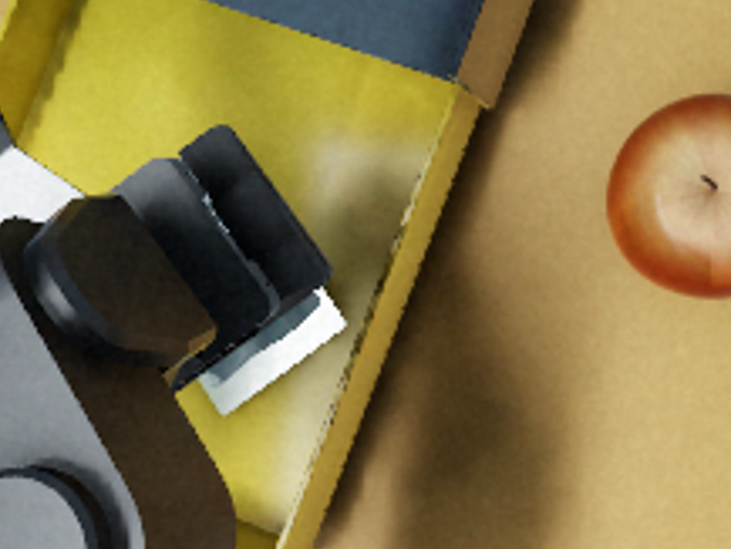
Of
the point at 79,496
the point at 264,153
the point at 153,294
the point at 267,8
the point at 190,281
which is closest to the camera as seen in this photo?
the point at 79,496

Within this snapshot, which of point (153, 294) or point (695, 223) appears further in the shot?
point (695, 223)

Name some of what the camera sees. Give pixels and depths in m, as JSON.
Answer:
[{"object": "red apple", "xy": [688, 220], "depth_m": 0.486}]

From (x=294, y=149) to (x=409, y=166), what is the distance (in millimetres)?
51

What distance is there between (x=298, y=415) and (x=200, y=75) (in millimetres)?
154

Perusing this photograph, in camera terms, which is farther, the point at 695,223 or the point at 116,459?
the point at 695,223

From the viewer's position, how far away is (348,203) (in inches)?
23.09

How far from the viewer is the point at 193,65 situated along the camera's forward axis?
0.607m

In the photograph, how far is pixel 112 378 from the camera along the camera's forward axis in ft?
1.221

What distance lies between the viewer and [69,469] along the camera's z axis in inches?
13.60

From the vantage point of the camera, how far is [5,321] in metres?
0.354

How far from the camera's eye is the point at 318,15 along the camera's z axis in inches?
21.14

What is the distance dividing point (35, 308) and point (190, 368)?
0.109 m

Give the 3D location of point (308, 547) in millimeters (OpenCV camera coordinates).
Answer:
(-23, 112, 583)

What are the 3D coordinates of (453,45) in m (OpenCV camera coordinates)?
(0.034, -0.088, 0.522)

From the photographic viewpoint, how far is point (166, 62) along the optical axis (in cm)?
61.0

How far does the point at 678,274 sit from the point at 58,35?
30.2 centimetres

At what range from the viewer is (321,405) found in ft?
1.927
